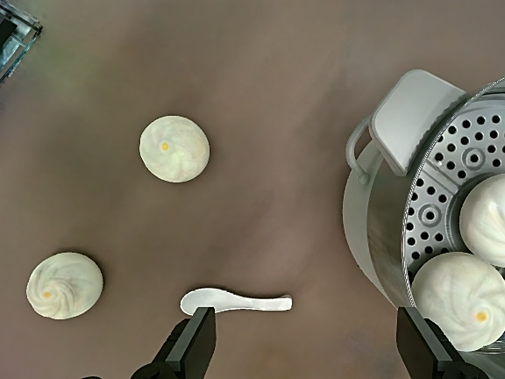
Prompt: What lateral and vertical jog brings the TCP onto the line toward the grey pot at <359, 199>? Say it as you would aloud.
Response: fifty-seven millimetres right / twenty-six millimetres up

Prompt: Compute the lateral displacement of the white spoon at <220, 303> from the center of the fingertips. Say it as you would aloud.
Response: one hundred seven millimetres left

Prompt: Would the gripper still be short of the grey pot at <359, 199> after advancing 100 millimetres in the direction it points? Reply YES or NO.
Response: YES

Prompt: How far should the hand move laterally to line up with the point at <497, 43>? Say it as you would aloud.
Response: two hundred fifty-nine millimetres right

